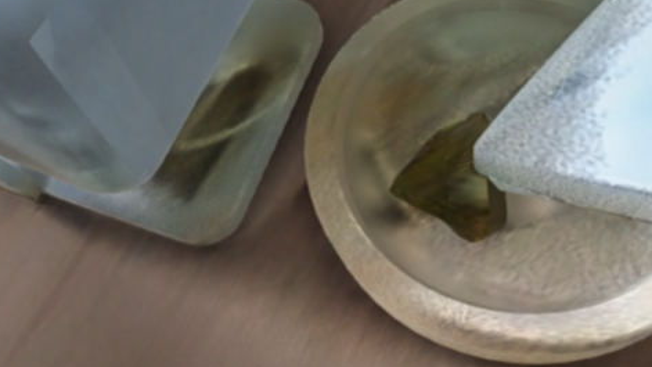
nearer the camera? the spot at pixel (595, 115) or the spot at pixel (385, 20) the spot at pixel (595, 115)
Let me know the depth of the spot at pixel (407, 126). A rough figure will do. 27 cm
Measure the spot at pixel (428, 193) to the spot at pixel (510, 283), straight line. A rough figure will do. 5 cm
